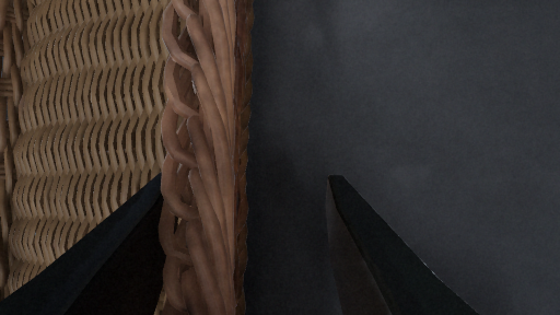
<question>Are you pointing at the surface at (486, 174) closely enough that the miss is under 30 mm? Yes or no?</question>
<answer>No.</answer>
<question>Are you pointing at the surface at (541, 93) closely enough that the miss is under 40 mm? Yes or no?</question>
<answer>No.</answer>
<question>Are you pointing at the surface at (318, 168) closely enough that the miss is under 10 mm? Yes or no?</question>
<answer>No.</answer>
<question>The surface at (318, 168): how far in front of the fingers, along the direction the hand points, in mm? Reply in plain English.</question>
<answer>In the pointing direction, the distance still to close between the jaws and the surface at (318, 168) is 29 mm.</answer>
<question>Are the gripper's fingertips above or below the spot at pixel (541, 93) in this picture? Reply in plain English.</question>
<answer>The gripper's fingertips appear below the spot at pixel (541, 93) in the picture.</answer>
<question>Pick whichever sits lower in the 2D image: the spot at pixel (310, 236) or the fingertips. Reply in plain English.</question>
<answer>In the 2D image, the spot at pixel (310, 236) appears lower than the fingertips.</answer>
